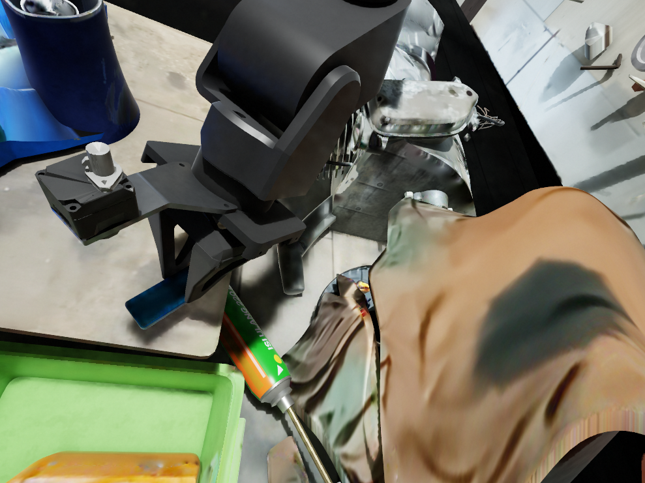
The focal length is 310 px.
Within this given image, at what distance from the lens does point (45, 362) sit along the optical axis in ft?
1.044

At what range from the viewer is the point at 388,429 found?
0.935 ft

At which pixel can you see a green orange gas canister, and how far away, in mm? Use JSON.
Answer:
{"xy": [260, 364], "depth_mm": 390}

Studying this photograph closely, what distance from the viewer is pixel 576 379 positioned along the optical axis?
0.609 ft

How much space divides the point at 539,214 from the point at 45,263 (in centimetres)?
42.3

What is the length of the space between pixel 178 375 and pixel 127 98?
1.009ft

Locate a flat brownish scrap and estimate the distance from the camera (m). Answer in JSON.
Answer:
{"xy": [281, 466], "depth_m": 0.411}

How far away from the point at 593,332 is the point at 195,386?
1.369ft

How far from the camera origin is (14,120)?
0.822 ft

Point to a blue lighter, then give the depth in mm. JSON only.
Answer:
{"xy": [167, 289], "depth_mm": 244}

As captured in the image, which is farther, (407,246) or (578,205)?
(407,246)

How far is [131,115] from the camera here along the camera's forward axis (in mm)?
324

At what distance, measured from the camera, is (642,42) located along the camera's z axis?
37.7cm

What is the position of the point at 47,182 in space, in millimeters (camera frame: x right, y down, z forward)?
(-103, -22, 115)

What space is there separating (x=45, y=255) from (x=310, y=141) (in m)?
0.245

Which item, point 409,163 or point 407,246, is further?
point 409,163

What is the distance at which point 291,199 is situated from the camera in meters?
0.640

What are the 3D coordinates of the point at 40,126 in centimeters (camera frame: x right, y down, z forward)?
(-24.3, -10.0, 26.5)

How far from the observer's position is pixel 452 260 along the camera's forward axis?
320 mm
